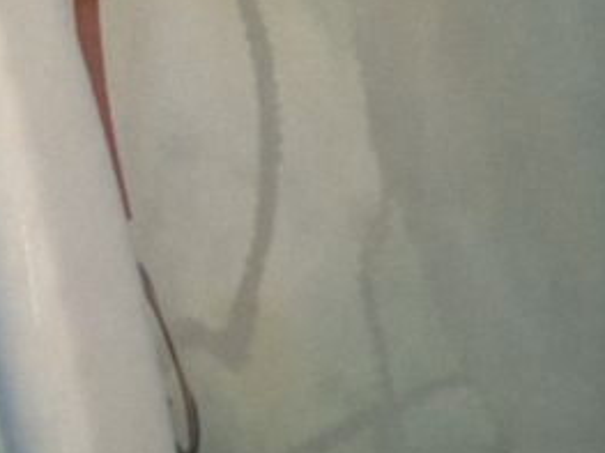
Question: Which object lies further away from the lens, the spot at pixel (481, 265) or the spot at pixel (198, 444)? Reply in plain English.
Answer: The spot at pixel (198, 444) is further.

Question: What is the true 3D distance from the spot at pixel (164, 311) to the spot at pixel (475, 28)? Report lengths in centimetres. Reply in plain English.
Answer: I get 9.3 centimetres.

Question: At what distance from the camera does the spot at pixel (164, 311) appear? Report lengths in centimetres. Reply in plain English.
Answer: Its depth is about 22.3 centimetres.

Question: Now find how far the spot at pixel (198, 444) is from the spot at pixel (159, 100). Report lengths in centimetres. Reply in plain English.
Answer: My estimate is 5.1 centimetres.

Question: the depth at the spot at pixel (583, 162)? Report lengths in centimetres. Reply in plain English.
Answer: I'd say 13.5 centimetres.

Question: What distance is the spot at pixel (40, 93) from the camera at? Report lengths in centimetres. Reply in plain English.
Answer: Its depth is about 6.5 centimetres.

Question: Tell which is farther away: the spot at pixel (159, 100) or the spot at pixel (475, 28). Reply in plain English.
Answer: The spot at pixel (159, 100) sits farther back.

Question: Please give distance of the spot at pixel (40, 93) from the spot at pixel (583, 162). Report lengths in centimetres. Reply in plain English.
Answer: roughly 8.0 centimetres

